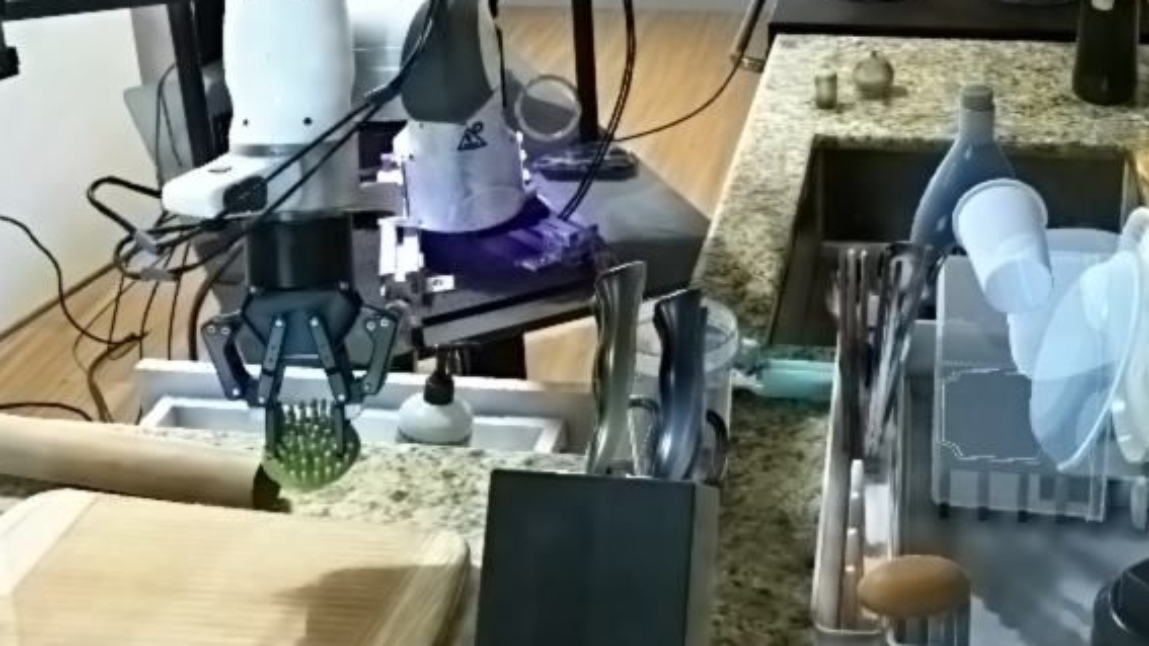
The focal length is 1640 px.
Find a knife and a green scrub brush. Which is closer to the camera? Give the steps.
Knife: pixel (677, 391), depth ≈ 100.8 cm
Green scrub brush: pixel (309, 438), depth ≈ 118.1 cm
Comparison: 100.8 < 118.1
Closer to the camera: knife
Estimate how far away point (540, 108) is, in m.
2.468
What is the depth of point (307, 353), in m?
1.156
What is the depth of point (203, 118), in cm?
202.9
